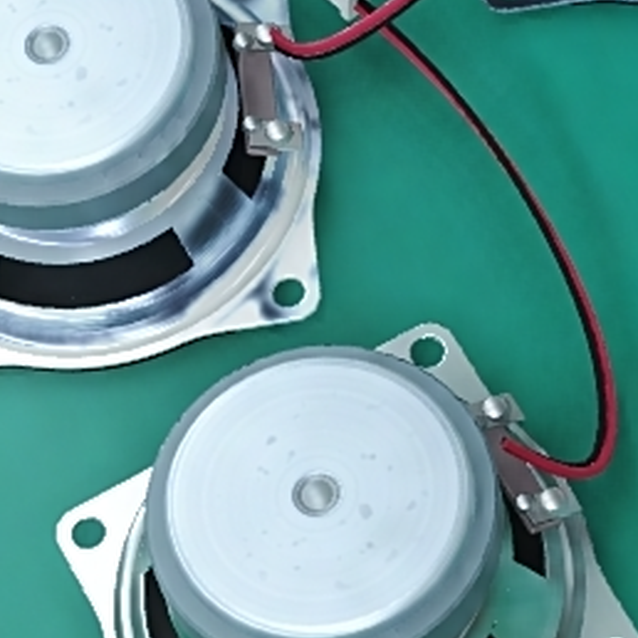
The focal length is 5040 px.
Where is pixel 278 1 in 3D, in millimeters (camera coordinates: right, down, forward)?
(-6, -46, 728)

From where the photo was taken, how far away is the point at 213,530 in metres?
0.66

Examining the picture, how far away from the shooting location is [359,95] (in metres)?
0.72

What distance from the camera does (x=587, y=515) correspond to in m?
0.69

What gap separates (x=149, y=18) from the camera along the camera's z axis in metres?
0.69

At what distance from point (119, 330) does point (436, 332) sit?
4.4 cm

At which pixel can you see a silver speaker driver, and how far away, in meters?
(164,90), 0.687 meters

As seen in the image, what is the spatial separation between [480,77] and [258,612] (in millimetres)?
106

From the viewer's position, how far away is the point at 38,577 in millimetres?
694

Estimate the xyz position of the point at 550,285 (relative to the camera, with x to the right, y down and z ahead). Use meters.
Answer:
(0.032, -0.005, 0.704)

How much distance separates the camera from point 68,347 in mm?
705

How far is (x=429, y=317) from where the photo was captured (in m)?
0.70

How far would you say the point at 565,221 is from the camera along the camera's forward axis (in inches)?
27.90

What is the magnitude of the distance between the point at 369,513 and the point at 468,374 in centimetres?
4.9
